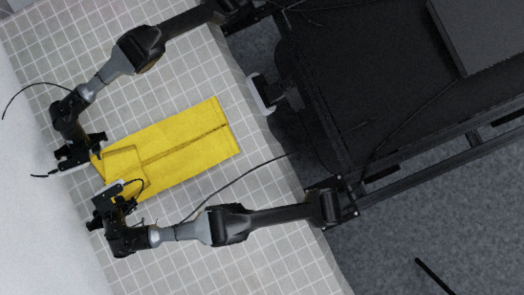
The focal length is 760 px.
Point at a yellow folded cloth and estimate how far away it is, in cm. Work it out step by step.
Pixel: (178, 157)
Edges: (151, 125), (179, 182)
Size in the image = sqrt((179 - 151)^2 + (182 - 125)^2) = 64 px
True size: about 17.7 cm
Depth = focal length * true size / size in the image = 760 * 17.7 / 64 = 210.2 cm
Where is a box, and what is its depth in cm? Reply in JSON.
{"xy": [492, 11], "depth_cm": 198.7}
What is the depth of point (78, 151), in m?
1.941
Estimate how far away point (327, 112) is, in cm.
208.8
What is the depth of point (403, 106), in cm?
205.7
